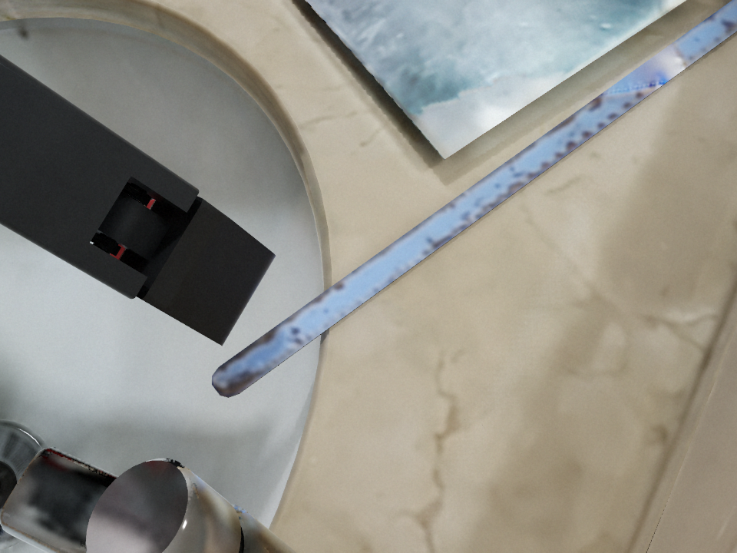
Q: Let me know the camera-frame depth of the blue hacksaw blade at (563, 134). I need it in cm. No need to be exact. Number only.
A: 45
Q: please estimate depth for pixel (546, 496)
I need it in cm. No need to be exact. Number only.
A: 39
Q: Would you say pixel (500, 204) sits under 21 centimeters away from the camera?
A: No.
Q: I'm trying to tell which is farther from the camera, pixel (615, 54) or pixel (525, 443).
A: pixel (615, 54)
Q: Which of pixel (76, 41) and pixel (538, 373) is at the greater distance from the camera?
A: pixel (76, 41)
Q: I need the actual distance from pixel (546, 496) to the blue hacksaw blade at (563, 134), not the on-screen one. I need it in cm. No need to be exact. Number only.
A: 15
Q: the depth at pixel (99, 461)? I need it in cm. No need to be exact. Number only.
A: 52
